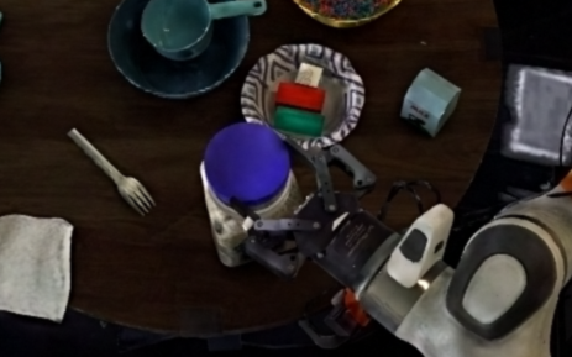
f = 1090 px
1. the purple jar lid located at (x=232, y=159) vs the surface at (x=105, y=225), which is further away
The surface at (x=105, y=225), it's more distant.
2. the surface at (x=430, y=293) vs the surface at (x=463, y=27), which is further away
The surface at (x=463, y=27), it's more distant.
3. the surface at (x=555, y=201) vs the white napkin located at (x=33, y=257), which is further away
The white napkin located at (x=33, y=257), it's more distant.
